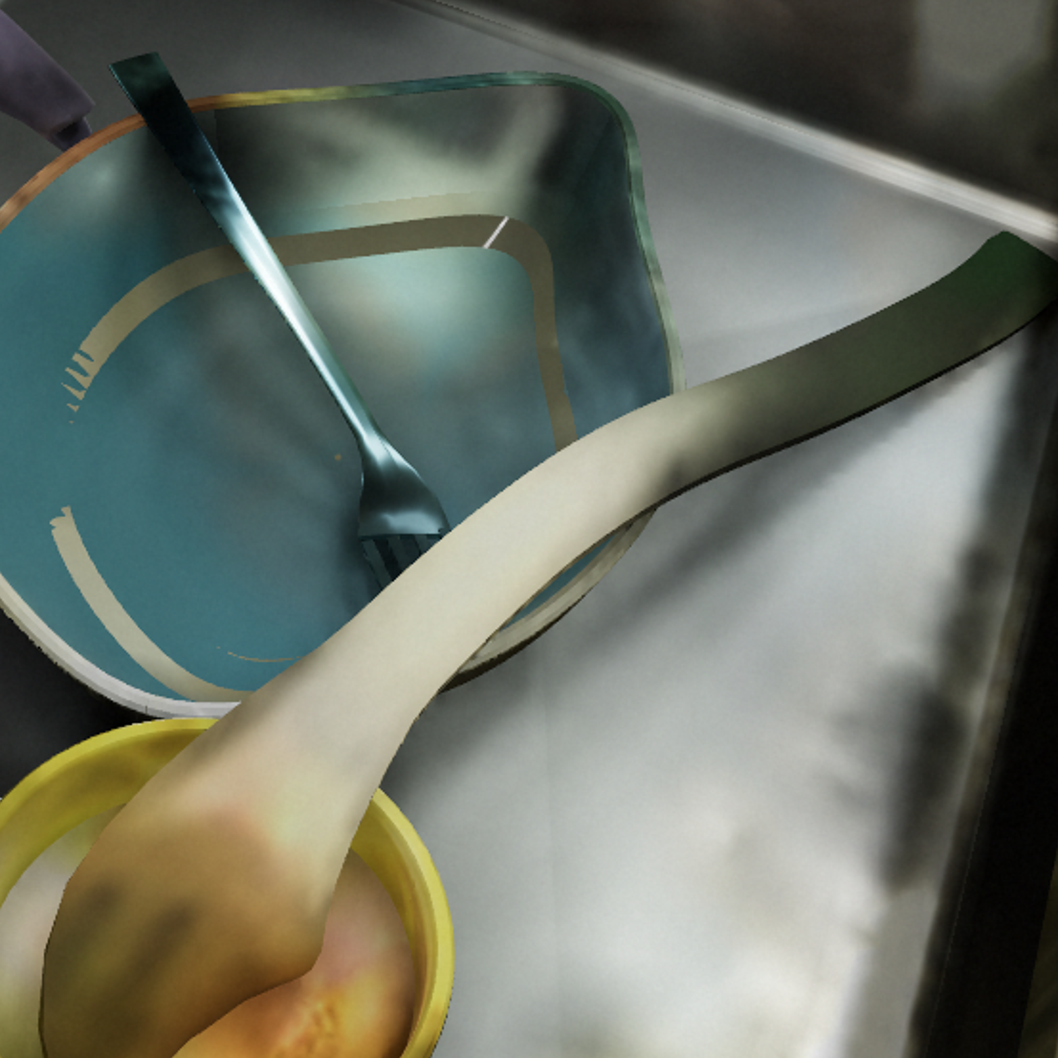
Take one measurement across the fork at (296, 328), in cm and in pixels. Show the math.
True size: about 14.8 cm
Endpoints: (153, 51), (406, 539)
Size in pixels = sqrt((406 - 153)^2 + (539 - 51)^2) = 550 px
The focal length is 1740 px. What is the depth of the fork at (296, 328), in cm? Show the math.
Depth = focal length * true size / size in pixels = 1740 * 14.8 / 550 = 46.8 cm
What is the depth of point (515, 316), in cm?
49.7
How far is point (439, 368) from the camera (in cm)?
49.0
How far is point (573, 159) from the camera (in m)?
0.498
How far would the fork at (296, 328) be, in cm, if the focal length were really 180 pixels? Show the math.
Depth = focal length * true size / size in pixels = 180 * 14.8 / 550 = 4.8 cm
